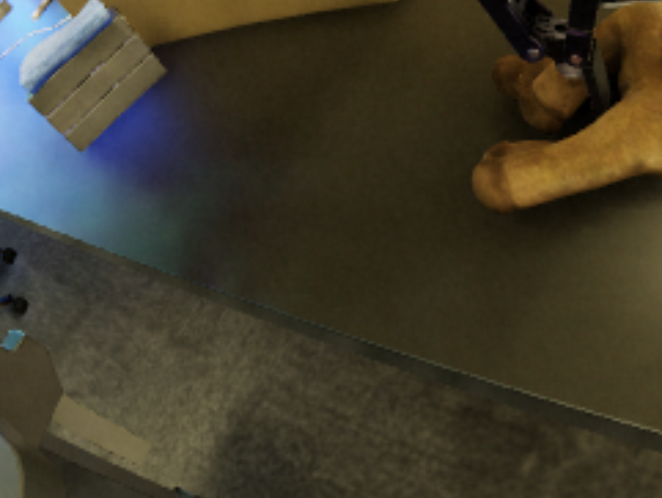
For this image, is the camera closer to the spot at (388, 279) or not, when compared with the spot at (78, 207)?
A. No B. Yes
B
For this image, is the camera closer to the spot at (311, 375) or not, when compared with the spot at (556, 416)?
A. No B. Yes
A
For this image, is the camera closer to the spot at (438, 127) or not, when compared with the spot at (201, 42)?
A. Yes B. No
A
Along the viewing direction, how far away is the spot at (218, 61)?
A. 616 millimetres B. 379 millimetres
A
